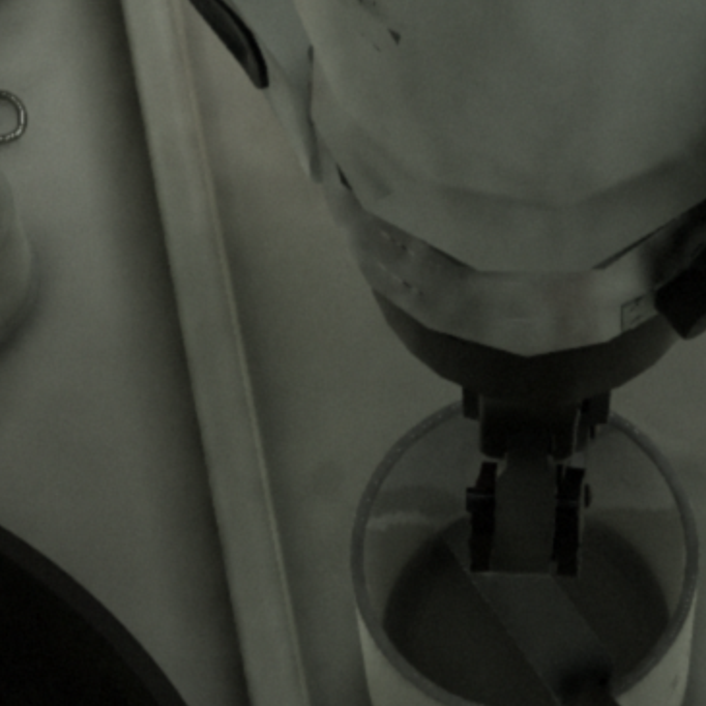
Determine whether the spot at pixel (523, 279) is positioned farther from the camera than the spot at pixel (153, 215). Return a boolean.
false
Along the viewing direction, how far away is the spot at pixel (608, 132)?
888 millimeters
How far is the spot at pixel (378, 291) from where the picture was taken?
997 millimeters
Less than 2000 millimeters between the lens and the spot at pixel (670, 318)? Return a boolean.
true
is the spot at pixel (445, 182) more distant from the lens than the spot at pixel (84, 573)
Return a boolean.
false
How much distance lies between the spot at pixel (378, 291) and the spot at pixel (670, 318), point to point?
62 millimeters
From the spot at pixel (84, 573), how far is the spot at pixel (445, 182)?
351 millimeters
